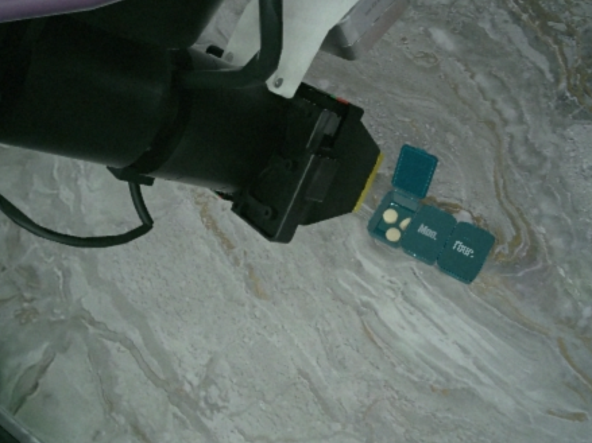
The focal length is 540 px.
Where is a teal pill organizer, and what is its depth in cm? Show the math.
Position in the image: (464, 255)
Endpoints: (390, 189), (494, 241)
Span in pixels = √((494 − 390)² + (241 − 189)²) = 116 px
True span ≈ 8.4 cm
Distance from the camera = focal length × true span ÷ span in pixels = 540 × 8.4 ÷ 116 = 39.1 cm
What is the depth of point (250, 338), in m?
0.416
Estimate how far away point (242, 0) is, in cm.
55.9
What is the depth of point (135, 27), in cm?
15.7
